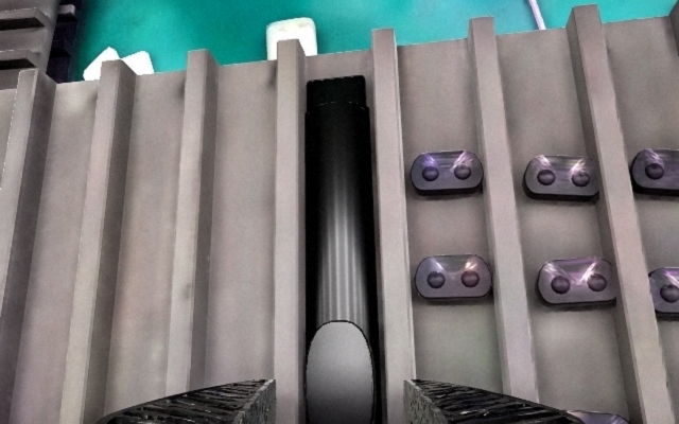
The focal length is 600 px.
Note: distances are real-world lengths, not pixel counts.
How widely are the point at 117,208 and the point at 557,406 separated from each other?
15.1 centimetres

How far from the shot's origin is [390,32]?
19.8 centimetres

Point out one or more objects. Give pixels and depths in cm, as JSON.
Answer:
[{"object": "small dark block", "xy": [439, 169], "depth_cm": 18.6}, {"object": "dark grey tube", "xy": [336, 401], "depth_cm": 16.8}]

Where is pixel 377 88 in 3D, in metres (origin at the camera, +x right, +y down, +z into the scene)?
(0.012, -0.040, 0.193)

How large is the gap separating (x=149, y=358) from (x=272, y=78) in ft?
0.34

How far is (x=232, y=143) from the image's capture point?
0.21 m

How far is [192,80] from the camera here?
0.20 meters

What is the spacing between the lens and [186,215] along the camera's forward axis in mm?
190

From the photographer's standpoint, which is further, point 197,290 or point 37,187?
point 37,187

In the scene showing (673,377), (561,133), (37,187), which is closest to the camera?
(673,377)

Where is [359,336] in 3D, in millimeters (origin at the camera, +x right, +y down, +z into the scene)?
(6, 36, 172)

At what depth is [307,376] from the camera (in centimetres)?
17.1

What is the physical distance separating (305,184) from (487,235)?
6.0 cm

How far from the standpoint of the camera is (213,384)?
18.4 centimetres

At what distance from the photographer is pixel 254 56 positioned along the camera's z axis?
0.45 metres

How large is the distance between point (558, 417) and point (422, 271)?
69mm

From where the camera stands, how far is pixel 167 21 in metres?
0.47

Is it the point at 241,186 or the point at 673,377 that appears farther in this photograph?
the point at 241,186
